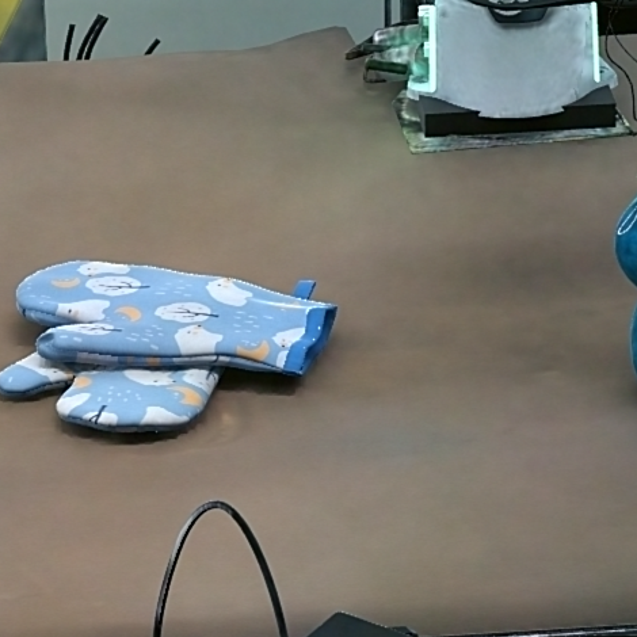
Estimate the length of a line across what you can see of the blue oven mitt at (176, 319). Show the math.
Actual size ~ 25.6 cm
Edges: (17, 306), (330, 332)
Size in the image = sqrt((330 - 17)**2 + (332 - 306)**2) = 314 px
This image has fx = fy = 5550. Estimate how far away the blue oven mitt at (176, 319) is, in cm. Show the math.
Depth = focal length * actual size / size in the image = 5550 * 25.6 / 314 = 452.5 cm
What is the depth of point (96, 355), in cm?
444.7
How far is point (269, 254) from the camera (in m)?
4.694
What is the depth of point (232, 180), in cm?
484.3
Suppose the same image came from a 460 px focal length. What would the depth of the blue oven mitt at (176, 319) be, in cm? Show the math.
Depth = focal length * actual size / size in the image = 460 * 25.6 / 314 = 37.5 cm
